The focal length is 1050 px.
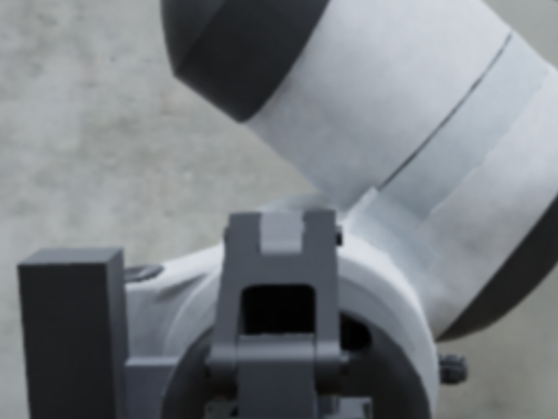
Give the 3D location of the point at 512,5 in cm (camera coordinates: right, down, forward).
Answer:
(20.8, -18.2, 94.0)

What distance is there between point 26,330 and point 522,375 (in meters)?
0.724

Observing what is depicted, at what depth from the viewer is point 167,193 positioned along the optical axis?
0.967 meters

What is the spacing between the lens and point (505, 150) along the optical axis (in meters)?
0.365

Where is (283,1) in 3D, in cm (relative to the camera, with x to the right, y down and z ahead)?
(0.2, -7.0, 35.8)

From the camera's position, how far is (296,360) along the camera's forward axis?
19.3cm

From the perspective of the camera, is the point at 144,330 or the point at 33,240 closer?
the point at 144,330

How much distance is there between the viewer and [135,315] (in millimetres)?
327

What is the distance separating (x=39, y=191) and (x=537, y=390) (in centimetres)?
49.2

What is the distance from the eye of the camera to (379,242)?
374 millimetres

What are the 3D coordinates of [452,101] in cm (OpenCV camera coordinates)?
(6.0, -3.7, 36.3)

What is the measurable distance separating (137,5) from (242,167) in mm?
172

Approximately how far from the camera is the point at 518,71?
0.374 m

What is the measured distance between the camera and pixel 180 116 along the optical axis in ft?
3.161

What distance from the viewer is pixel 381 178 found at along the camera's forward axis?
375mm

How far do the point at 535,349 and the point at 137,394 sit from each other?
2.271ft

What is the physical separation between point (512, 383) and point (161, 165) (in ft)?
1.242

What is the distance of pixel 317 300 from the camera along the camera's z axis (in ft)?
0.678

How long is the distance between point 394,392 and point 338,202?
135 millimetres
